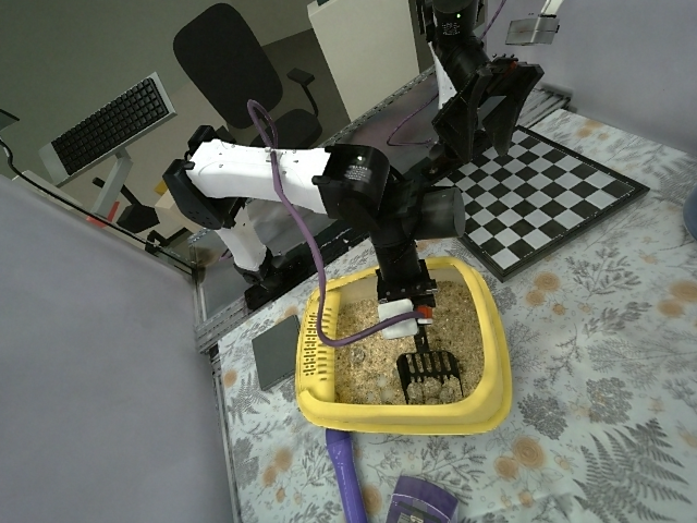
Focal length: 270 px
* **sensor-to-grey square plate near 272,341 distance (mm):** 650
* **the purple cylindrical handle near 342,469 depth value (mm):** 451
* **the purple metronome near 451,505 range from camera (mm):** 384
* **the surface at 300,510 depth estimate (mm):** 480
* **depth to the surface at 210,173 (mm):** 330
